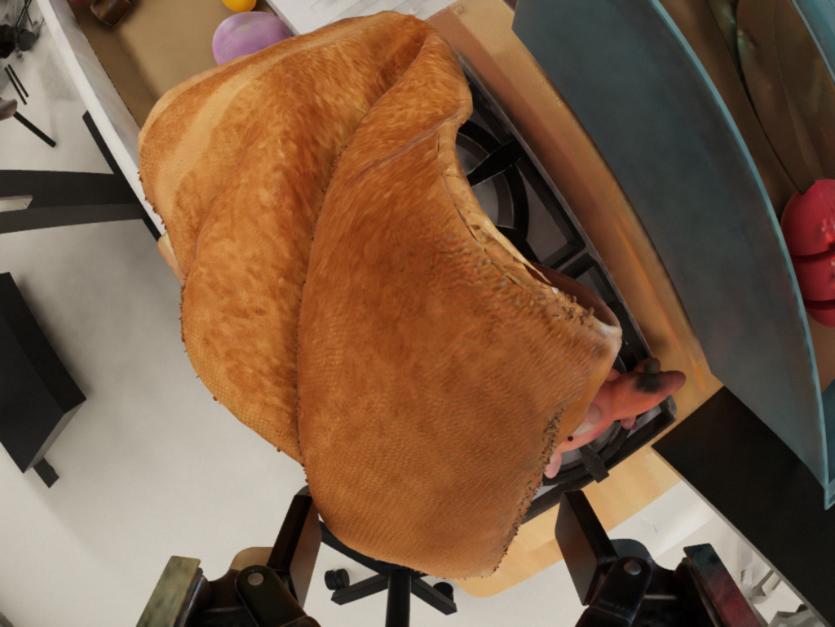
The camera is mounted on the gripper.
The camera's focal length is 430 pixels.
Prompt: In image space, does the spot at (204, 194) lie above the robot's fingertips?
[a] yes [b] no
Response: [a]

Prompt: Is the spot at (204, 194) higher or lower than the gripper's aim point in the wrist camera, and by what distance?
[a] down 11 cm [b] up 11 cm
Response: [b]

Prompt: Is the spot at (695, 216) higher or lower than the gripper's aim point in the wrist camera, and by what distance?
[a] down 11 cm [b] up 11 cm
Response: [b]

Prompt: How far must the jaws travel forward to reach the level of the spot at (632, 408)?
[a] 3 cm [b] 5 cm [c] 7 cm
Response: [c]

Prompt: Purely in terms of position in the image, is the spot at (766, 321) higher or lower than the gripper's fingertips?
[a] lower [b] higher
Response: [b]

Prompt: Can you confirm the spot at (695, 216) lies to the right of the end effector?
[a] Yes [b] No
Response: [a]

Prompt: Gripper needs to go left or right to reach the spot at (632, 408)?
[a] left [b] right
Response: [b]

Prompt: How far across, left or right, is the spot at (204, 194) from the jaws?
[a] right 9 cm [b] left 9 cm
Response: [b]

